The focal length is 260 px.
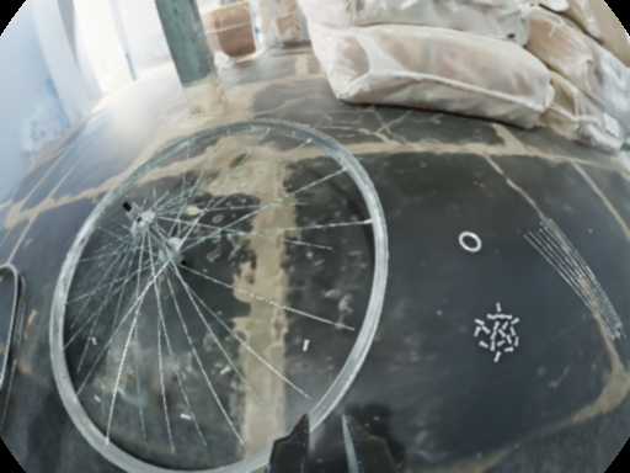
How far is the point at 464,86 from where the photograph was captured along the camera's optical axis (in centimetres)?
56.9

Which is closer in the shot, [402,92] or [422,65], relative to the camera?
[422,65]

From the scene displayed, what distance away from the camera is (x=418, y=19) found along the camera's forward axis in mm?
501

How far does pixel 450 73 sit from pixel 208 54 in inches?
30.34

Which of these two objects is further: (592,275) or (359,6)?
(359,6)

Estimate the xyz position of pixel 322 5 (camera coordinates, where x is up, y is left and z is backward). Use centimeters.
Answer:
(78.8, -2.7, -62.9)

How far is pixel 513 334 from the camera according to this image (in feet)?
0.814

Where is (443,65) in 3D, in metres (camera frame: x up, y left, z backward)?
(0.477, -0.360, -0.547)

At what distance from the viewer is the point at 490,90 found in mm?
558

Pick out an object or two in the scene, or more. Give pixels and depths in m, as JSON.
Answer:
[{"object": "silver spoked bicycle wheel", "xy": [353, 169], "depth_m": 0.326}, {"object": "grey pillar", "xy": [188, 40], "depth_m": 0.584}]

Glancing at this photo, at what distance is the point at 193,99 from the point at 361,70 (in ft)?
1.935

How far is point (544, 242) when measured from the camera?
0.336 meters

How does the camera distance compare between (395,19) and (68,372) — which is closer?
(68,372)

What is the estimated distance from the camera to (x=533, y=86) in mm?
493

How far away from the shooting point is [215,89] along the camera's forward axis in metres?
0.755

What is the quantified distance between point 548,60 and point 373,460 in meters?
1.191

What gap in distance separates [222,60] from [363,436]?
72.03 inches

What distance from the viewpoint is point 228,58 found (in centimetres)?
129.5
